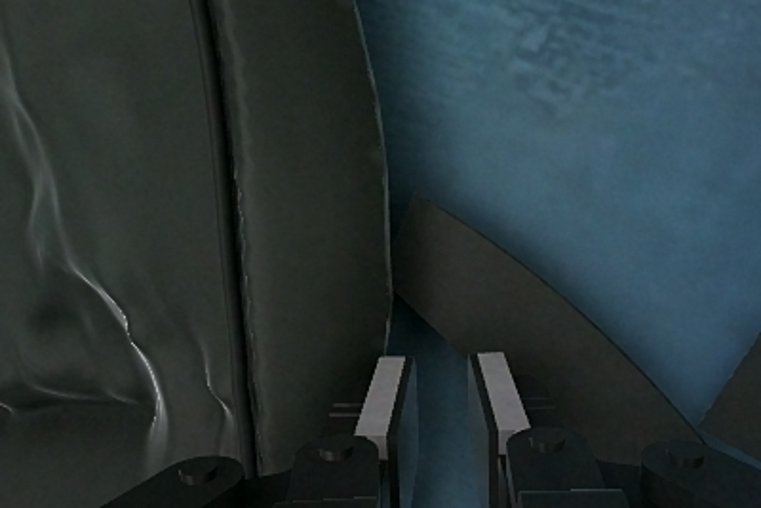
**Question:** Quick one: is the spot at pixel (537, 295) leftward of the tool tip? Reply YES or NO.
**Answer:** NO

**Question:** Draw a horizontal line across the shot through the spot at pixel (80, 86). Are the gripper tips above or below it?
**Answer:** below

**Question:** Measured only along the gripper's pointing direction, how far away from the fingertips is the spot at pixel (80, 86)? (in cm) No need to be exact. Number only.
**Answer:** 2

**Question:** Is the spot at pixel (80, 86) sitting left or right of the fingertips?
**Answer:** left

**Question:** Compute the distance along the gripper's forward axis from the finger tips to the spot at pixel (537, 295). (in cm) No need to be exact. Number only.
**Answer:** 1

